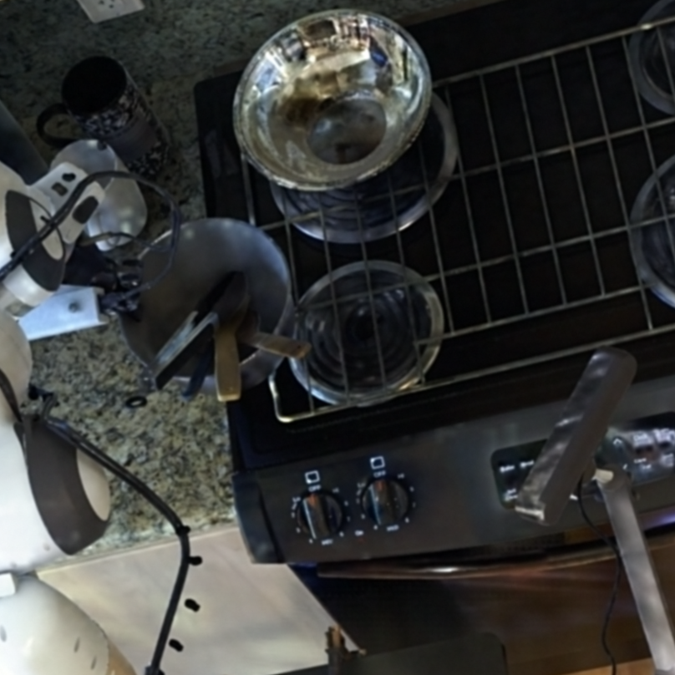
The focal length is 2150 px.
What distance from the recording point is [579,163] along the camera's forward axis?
2.493 m

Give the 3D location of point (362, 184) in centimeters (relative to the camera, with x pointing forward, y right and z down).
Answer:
(255.0, 3.0, -18.1)

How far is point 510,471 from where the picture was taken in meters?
2.370

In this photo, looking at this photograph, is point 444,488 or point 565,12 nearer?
point 444,488

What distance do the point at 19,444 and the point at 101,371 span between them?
2.659 feet

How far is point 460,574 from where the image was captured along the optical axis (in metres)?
2.487

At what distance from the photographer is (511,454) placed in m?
2.369

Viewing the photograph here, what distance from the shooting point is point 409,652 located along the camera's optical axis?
7.705 ft

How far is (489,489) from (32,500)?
2.521 ft

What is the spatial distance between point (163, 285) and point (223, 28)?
1.294 ft

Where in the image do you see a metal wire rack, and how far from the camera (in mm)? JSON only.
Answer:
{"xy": [581, 347], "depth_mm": 2366}

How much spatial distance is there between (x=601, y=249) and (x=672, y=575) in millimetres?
495

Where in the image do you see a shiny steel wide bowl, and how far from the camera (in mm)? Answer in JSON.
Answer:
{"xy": [312, 75], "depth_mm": 2597}

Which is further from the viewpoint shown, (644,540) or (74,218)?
(74,218)

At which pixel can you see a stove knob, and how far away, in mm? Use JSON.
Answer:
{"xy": [383, 494], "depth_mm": 2361}

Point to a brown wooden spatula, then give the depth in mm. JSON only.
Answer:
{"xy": [244, 332], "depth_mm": 2355}

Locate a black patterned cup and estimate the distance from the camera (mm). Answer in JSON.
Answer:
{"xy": [91, 83], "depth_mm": 2607}

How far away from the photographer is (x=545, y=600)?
2729mm

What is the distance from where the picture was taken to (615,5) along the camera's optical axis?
8.445ft

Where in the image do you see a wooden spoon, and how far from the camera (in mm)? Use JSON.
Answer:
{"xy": [231, 380], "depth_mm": 2226}

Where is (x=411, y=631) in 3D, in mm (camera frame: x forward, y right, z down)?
(2774, 96, 381)

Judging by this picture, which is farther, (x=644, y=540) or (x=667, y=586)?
(x=667, y=586)

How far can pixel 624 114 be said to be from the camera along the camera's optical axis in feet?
8.218
